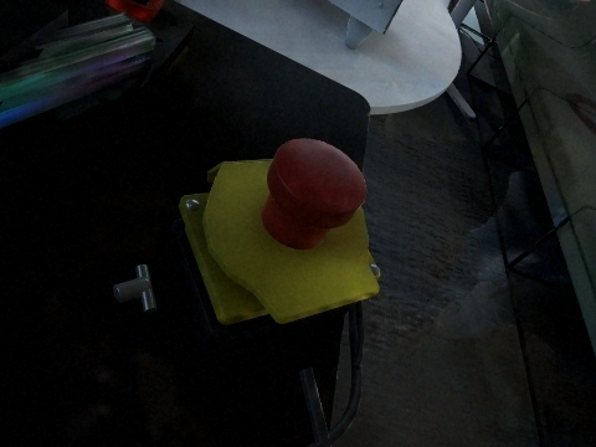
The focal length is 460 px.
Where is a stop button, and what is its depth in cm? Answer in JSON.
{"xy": [265, 247], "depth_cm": 18.3}
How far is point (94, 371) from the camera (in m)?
0.179
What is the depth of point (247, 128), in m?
0.306
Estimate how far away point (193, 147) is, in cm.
27.4
